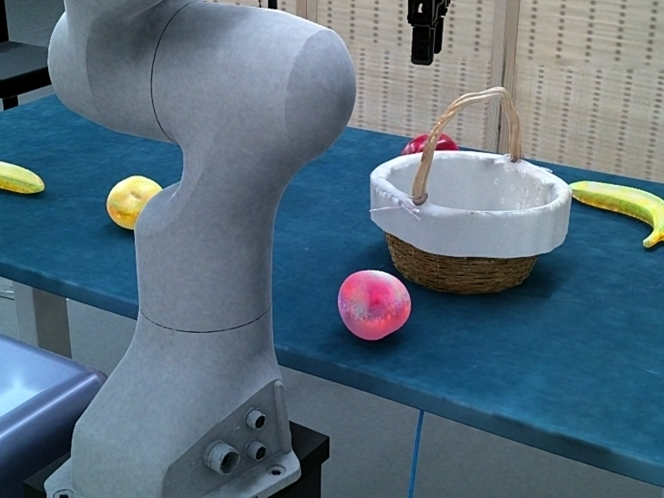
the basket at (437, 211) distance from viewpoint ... 1.19 metres
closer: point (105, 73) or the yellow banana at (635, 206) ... point (105, 73)
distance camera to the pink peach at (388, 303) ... 1.11 metres
